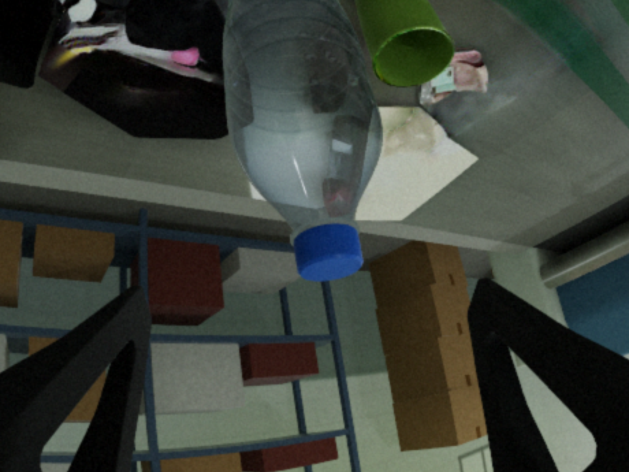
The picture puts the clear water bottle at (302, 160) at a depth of 19.9 cm.
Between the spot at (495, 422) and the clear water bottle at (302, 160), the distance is 13.7 cm.
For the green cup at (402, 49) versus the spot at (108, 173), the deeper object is the spot at (108, 173).
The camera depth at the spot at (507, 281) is 131.5 cm.
